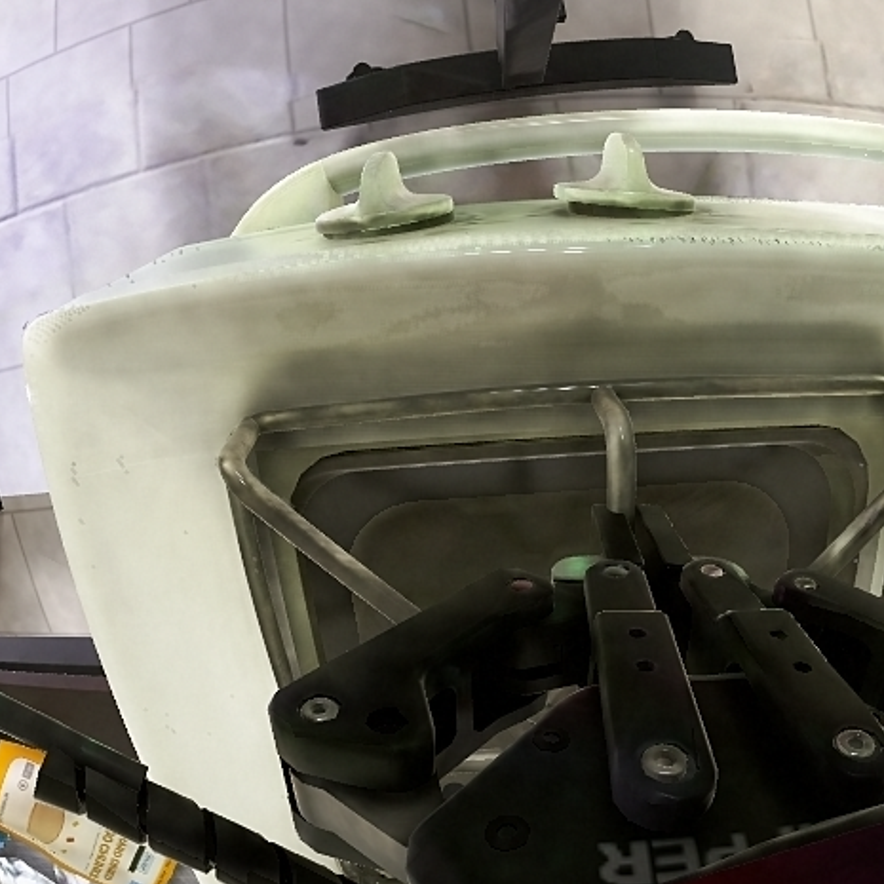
1. The stove at (521, 134) sideways from the fingers: how far?
Options: right 2.3 cm | left 2.3 cm
left 2.3 cm
2. How far in front of the end effector tip, along its axis, is the stove at (521, 134)?
Options: 4.7 cm | 8.6 cm | 2.5 cm | 16.0 cm
16.0 cm
3. Point the gripper at the stove at (521, 134): going by the camera picture, up or down?
Options: down | up
up
